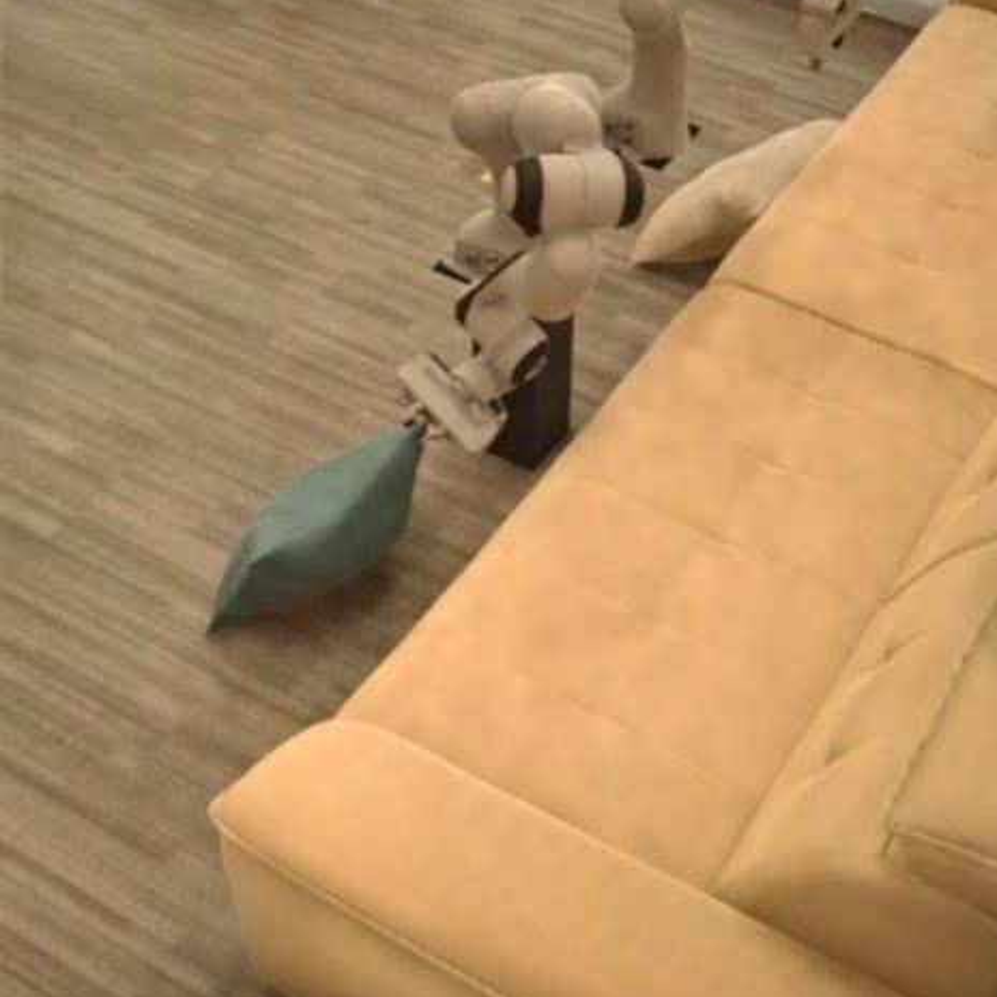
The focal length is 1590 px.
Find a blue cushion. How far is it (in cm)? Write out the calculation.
Pixel: (306, 557)
Edges: (294, 479), (345, 581)
Size in pixels = sqrt((345 - 294)^2 + (581 - 479)^2) = 114 px
Actual size ≈ 19.4 cm
Depth = focal length * actual size / size in pixels = 1590 * 19.4 / 114 = 270.6 cm
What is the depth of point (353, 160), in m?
3.86
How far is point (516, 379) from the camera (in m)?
2.73
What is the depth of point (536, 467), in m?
3.15
